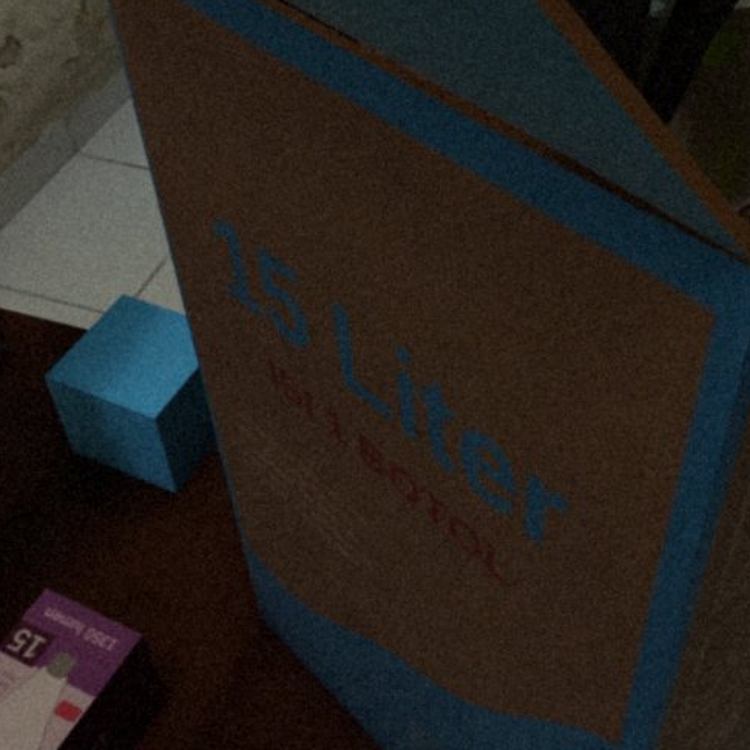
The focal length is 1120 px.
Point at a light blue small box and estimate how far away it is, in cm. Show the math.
Location: (131, 361)
Endpoints: (80, 338), (206, 455)
Size in pixels = sqrt((206 - 80)^2 + (455 - 338)^2) = 172 px
Real size ≈ 11.2 cm
Distance from the camera = focal length * real size / size in pixels = 1120 * 11.2 / 172 = 72.9 cm
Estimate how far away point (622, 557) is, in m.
0.300
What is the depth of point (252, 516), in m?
0.560
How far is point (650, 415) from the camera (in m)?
0.257
